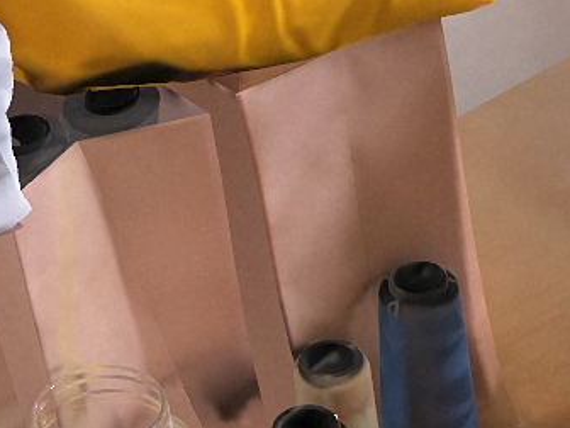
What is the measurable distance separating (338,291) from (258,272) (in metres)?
0.048

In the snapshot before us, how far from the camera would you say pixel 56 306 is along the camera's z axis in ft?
3.900

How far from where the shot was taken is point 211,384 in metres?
1.278

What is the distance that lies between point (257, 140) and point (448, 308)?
140mm

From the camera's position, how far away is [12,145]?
1193mm

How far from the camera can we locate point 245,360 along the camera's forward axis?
127.4 centimetres

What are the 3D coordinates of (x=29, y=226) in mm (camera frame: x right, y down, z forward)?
(-118, 6, 1161)

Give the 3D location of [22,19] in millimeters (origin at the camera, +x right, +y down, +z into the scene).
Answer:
(-126, -94, 1213)

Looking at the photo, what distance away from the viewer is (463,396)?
51.53 inches

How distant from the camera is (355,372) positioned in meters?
1.257

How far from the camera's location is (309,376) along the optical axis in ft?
4.125

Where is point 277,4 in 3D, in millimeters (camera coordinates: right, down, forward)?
(-4, -99, 1199)

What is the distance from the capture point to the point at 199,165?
1205 mm

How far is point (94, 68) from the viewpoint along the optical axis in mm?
1204

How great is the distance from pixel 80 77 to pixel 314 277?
0.165 m
